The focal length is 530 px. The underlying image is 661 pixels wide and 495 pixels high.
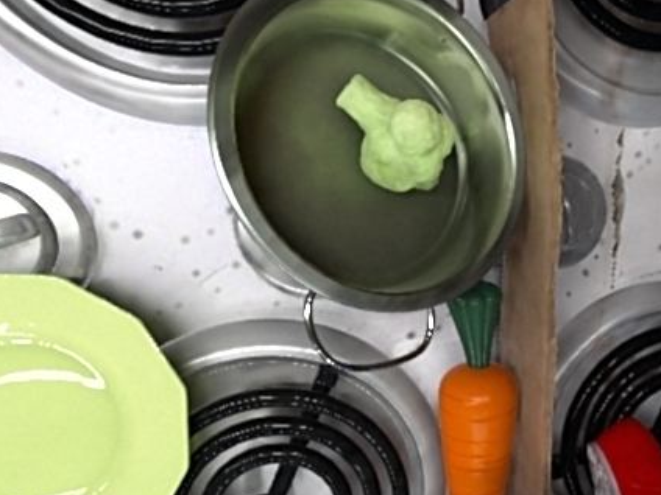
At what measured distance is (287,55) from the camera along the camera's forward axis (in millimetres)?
176

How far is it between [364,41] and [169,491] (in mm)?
153

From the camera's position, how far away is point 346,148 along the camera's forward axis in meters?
0.18

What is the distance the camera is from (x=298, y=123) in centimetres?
17.5

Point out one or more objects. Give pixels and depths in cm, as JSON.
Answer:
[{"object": "metal pot", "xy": [289, 98], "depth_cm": 17.5}, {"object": "orange carrot", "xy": [487, 417], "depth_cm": 16.9}]

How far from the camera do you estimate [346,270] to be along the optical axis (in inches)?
6.95

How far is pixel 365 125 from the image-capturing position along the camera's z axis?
16.3cm

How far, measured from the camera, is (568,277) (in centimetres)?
19.5

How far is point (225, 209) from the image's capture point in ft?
0.65

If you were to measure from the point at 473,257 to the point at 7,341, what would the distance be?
0.458 feet

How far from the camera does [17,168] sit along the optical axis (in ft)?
0.63

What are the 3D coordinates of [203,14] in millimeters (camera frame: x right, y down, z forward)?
(-29, -63, 177)

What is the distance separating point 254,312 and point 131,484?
0.210 feet

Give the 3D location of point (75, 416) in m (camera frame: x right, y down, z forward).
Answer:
(-0.069, 0.053, 0.185)
